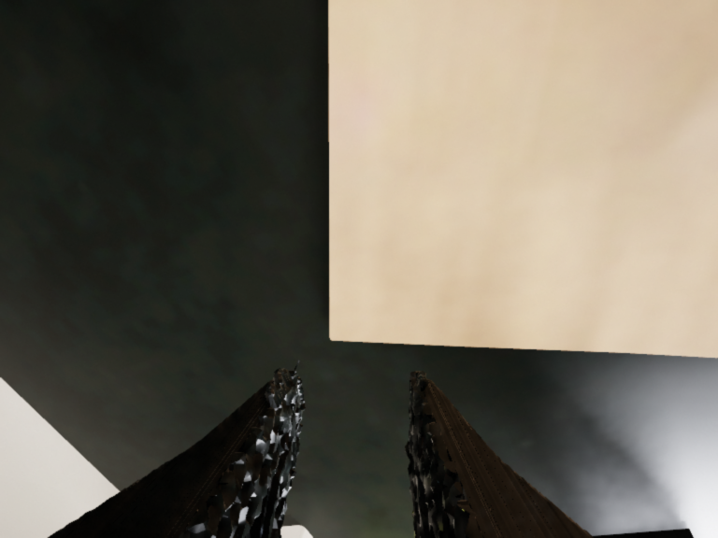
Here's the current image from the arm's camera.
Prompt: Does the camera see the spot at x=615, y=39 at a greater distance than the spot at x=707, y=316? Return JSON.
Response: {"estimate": false}

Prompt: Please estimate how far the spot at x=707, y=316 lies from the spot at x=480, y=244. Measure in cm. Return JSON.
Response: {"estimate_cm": 6.0}

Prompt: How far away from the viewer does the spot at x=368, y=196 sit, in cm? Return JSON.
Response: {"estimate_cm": 10.8}

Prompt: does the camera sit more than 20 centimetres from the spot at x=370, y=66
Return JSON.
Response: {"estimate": false}

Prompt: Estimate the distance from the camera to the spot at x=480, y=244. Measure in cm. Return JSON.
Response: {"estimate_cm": 10.8}

